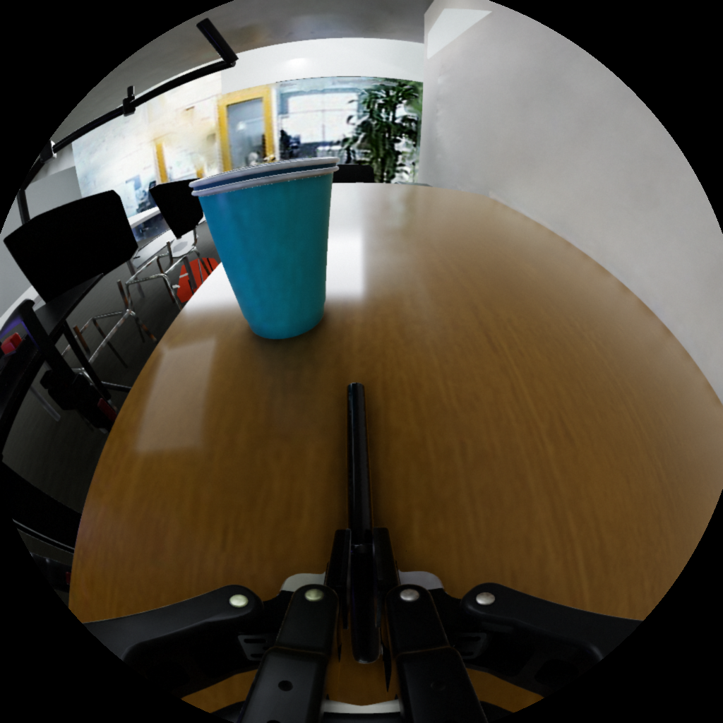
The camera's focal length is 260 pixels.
Q1. Find the distance between the black pen located at [354, 457] and the camera.
A1. The estimated depth of the black pen located at [354, 457] from the camera is 114 millimeters.

Q2. Find the distance between the blue cup located at [275, 234] and the camera.
A2. The estimated depth of the blue cup located at [275, 234] from the camera is 129 millimeters.

Q3. Find the distance between the spot at [391, 440] and the camera.
A3. The estimated depth of the spot at [391, 440] from the camera is 135 millimeters.

Q4. Find the distance between the spot at [440, 440] and the camera.
A4. The estimated depth of the spot at [440, 440] from the camera is 134 millimeters.

Q5. Find the distance between the spot at [464, 203] and the camera.
A5. The estimated depth of the spot at [464, 203] from the camera is 646 millimeters.

Q6. Find the distance between the spot at [536, 476] and the camera.
A6. The estimated depth of the spot at [536, 476] from the camera is 114 millimeters.

Q7. how far away is the spot at [157, 335] from the camera in this shot
A7. Along the camera's viewing axis, the spot at [157, 335] is 1364 millimeters out.

